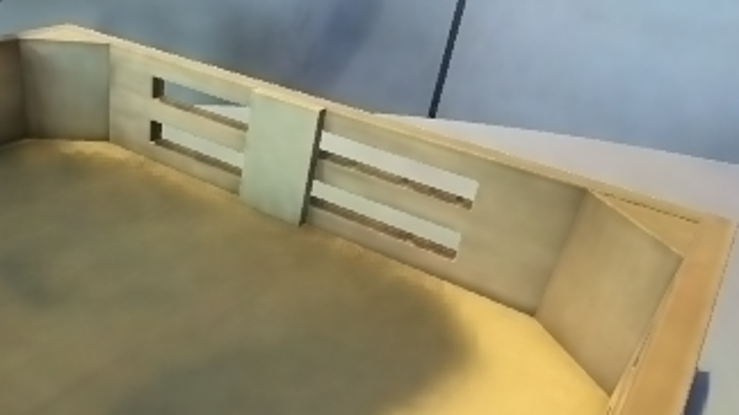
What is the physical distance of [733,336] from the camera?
282 millimetres

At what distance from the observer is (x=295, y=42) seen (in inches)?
46.71

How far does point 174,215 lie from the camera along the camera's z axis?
0.27 m

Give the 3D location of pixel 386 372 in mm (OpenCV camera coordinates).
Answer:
(3, 49, 208)

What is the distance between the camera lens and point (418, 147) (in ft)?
0.83

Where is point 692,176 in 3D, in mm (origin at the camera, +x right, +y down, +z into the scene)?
(164, -14, 434)

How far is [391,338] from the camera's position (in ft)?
0.74

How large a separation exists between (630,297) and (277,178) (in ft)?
0.42

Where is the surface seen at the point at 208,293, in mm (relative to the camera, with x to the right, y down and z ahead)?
(-54, 29, 224)

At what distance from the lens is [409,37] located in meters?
1.11

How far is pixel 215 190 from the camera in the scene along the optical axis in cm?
29.5

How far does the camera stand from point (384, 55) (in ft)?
3.71

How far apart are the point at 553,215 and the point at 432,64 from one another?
89.0 cm

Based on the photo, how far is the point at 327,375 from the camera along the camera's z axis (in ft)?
0.66
